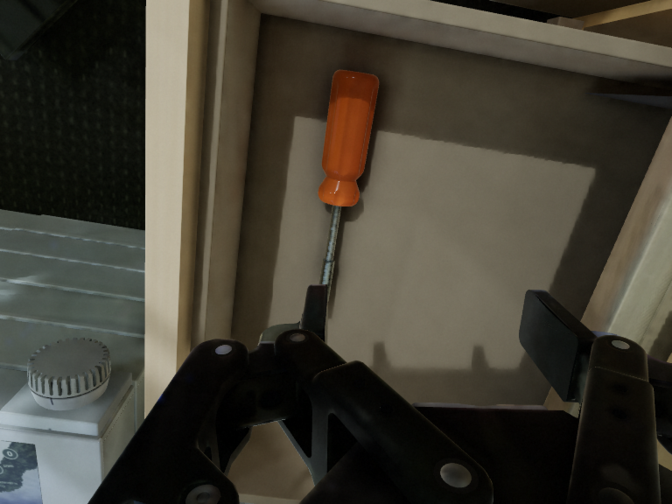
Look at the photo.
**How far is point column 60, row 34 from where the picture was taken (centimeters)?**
77.4 centimeters.

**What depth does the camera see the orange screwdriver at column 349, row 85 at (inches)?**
10.8 inches.

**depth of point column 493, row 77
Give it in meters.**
0.301 meters.

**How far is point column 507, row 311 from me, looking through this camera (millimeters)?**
367 millimeters.

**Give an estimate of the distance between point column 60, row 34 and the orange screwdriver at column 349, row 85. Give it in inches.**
29.7 inches.

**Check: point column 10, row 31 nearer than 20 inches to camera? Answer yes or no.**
No.

